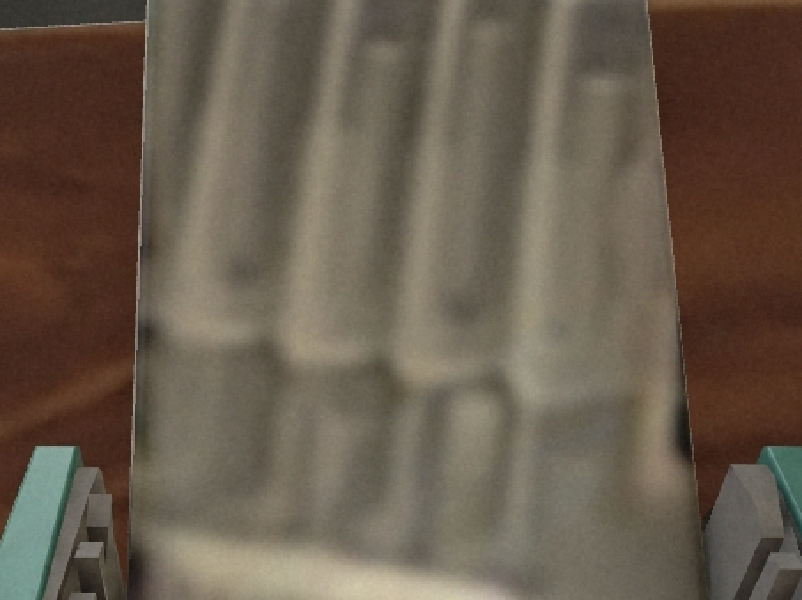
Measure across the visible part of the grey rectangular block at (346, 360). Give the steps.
Physical span ≈ 5.6 cm
Opposite edges: (134, 353), (685, 372)
Span in pixels = √((685 − 134)² + (372 − 353)²) = 551 px
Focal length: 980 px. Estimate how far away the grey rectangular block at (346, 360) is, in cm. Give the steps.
Depth = focal length × physical span / span in pixels = 980 × 5.6 / 551 = 10.0 cm
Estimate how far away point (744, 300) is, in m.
0.201
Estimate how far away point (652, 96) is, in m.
0.107
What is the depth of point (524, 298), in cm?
10.2
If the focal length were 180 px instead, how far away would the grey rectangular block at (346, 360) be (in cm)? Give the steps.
Depth = focal length × physical span / span in pixels = 180 × 5.6 / 551 = 1.8 cm
